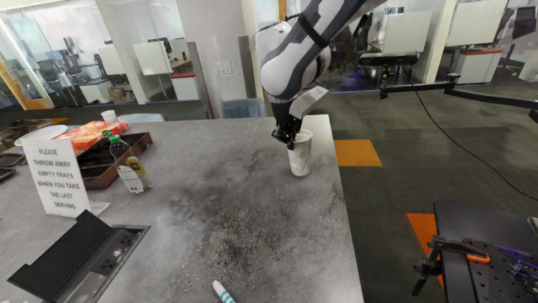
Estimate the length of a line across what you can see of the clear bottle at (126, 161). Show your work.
Real span ≈ 22.3 cm
Edges: (113, 135), (143, 194)
Span in pixels = √((143 - 113)² + (194 - 135)²) = 66 px
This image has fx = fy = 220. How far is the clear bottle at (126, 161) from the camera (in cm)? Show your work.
Distance from the camera = focal length × real span / span in pixels = 220 × 22.3 / 66 = 74.3 cm
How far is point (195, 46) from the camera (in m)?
2.144
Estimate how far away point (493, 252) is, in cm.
47.7
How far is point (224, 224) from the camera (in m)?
0.627
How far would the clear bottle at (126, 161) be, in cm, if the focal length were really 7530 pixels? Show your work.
Distance from the camera = focal length × real span / span in pixels = 7530 × 22.3 / 66 = 2544.2 cm
